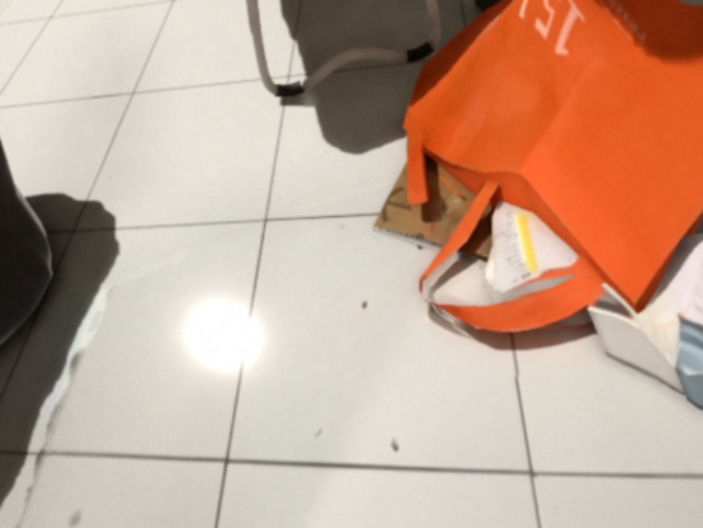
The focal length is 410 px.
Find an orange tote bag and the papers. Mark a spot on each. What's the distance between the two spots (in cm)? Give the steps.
Orange tote bag: at (608, 112), depth ~ 43.5 cm
Papers: at (622, 338), depth ~ 41.3 cm
Offset in the image plane ~ 23.4 cm
Depth offset = 43.5 - 41.3 = 2.2 cm
Distance = sqrt(offset in the image plane**2 + depth offset**2) = sqrt(23.4**2 + 2.2**2) = 23.5 cm
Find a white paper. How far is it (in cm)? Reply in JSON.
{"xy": [515, 257], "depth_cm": 45.9}
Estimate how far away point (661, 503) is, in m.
0.36
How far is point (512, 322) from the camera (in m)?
0.43
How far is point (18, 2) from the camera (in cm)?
100.8
